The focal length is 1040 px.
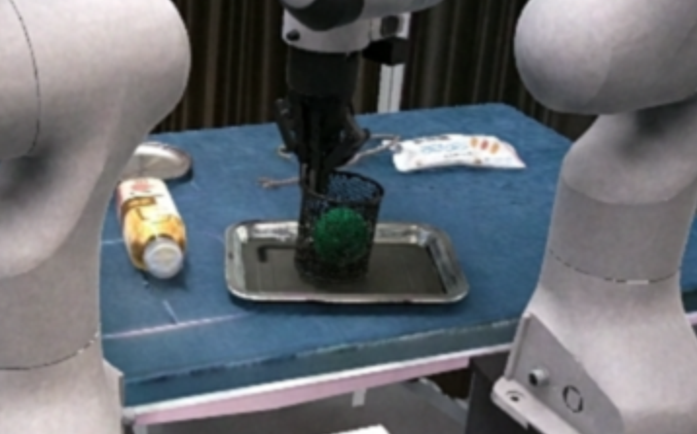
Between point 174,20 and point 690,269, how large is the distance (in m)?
0.761

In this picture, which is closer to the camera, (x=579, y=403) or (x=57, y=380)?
(x=57, y=380)

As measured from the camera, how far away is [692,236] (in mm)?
1296

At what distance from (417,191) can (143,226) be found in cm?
41.4

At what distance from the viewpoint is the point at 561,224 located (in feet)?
2.916

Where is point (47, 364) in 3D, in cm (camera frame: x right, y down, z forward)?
(-20.6, 10.2, 69.3)

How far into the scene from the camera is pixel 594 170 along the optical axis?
857 mm

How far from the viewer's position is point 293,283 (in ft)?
3.644

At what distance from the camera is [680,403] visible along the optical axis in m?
0.854

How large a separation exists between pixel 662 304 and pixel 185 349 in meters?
0.428

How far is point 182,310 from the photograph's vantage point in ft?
3.422

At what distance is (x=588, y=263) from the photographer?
874 millimetres

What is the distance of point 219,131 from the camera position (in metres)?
1.500

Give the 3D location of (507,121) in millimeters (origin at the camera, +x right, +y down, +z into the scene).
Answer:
(241, -146, 1621)

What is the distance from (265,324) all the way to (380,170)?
43.4 centimetres

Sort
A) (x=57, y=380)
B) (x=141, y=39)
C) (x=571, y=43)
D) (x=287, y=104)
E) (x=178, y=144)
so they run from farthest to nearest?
(x=178, y=144), (x=287, y=104), (x=571, y=43), (x=57, y=380), (x=141, y=39)

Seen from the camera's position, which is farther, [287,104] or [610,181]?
[287,104]
